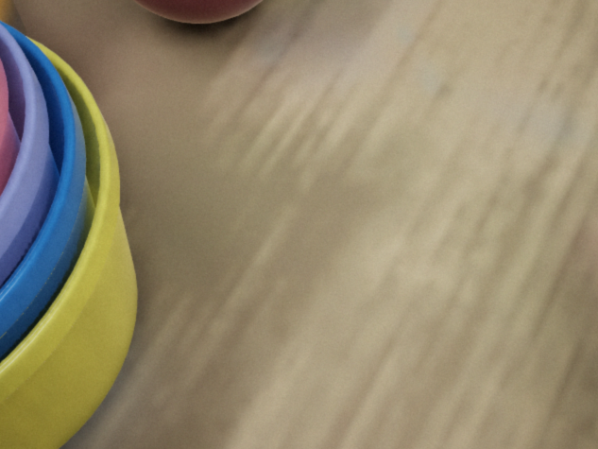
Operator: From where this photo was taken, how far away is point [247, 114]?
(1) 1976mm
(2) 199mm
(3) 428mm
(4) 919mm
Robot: (2) 199mm
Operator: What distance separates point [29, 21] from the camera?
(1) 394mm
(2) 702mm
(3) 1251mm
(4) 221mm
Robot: (4) 221mm
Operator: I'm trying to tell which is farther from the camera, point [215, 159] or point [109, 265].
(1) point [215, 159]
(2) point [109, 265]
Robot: (1) point [215, 159]
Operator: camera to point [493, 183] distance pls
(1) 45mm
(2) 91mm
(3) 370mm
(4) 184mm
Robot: (4) 184mm
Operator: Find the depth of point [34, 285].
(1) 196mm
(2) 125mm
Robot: (2) 125mm
